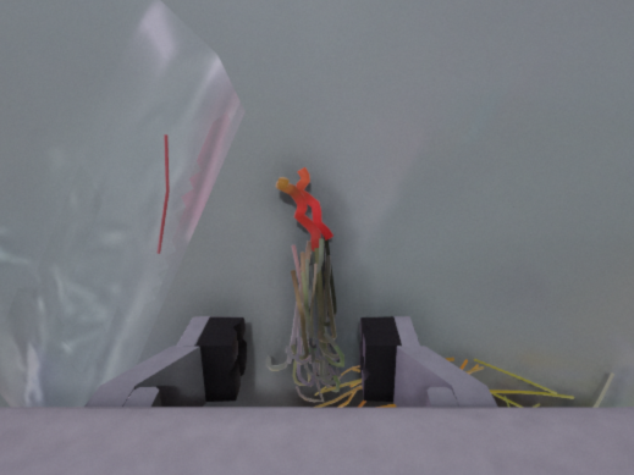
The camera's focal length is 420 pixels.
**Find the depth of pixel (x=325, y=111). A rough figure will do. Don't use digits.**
Eleven centimetres.

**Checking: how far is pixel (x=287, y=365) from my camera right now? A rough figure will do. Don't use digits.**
Fifteen centimetres.

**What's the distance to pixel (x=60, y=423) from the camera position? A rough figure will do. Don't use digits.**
Eight centimetres.

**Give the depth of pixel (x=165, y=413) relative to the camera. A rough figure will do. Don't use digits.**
Eight centimetres.

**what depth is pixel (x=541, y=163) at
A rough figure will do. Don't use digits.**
Twelve centimetres.

